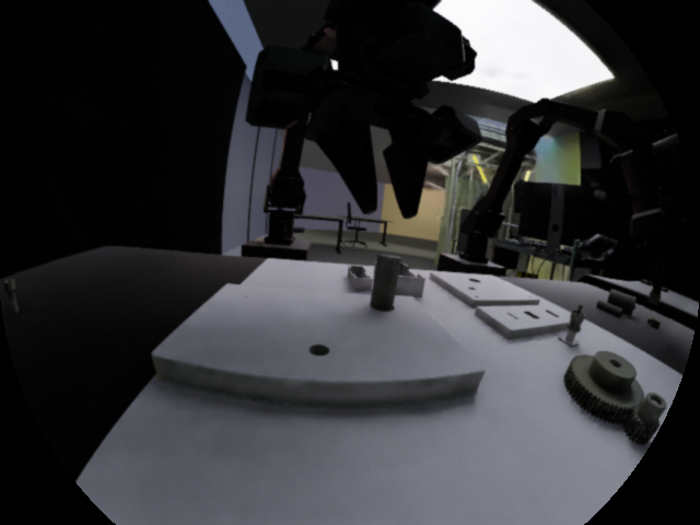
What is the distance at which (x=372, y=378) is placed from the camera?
88 millimetres

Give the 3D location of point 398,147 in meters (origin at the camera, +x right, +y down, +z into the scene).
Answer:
(0.037, -0.089, 0.170)

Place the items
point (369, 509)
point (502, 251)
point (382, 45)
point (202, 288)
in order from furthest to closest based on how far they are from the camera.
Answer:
point (502, 251) → point (202, 288) → point (382, 45) → point (369, 509)

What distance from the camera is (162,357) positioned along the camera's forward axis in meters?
0.075

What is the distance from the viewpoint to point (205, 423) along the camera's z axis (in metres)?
0.064

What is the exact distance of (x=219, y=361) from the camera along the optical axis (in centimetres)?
8.4

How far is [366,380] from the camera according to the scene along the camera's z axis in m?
0.087

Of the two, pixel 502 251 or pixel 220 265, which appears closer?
pixel 220 265

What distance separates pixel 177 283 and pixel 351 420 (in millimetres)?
222

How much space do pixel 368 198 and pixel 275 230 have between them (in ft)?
1.319

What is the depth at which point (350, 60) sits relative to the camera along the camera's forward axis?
14.0 cm

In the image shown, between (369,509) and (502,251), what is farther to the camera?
(502,251)

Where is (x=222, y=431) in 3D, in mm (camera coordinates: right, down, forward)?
(-45, 60, 63)

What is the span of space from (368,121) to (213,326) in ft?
0.479

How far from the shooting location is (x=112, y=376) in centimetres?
6.9

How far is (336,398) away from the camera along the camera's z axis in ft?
0.283

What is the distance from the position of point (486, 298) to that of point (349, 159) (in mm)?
192
